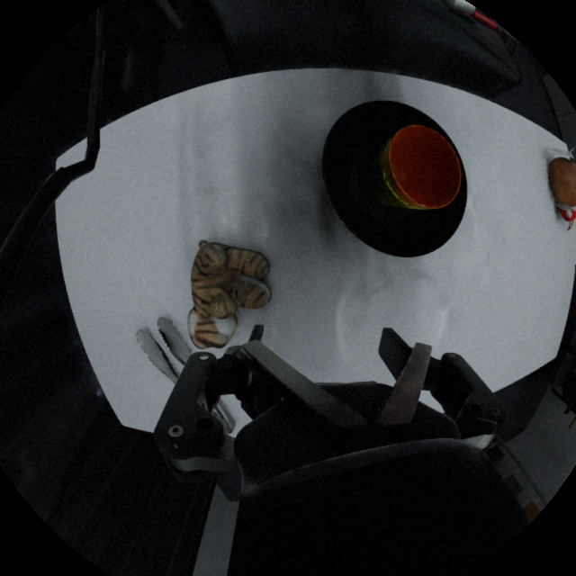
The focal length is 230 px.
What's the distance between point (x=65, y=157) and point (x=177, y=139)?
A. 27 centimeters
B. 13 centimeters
A

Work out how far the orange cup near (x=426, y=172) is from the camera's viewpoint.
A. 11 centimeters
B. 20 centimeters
B

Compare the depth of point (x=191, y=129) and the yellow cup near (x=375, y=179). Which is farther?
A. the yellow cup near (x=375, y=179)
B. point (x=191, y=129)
B

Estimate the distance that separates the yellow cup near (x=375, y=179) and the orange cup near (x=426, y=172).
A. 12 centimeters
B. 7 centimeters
B

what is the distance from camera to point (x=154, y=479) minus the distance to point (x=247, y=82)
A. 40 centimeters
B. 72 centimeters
A

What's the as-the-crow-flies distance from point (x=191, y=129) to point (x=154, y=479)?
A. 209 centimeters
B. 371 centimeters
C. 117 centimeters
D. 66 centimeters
C

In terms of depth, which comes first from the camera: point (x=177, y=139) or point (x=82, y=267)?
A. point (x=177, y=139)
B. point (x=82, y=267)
A

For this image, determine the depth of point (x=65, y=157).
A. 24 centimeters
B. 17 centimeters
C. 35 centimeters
A

